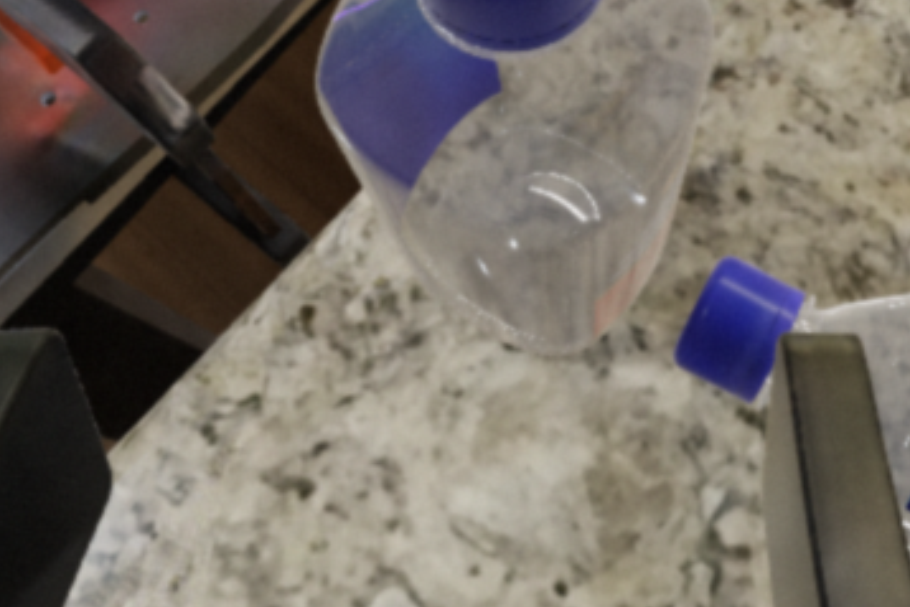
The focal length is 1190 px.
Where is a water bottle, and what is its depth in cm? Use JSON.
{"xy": [575, 161], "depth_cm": 19.3}
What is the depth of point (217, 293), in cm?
118.9
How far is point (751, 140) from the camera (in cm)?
34.0
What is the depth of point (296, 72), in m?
1.271
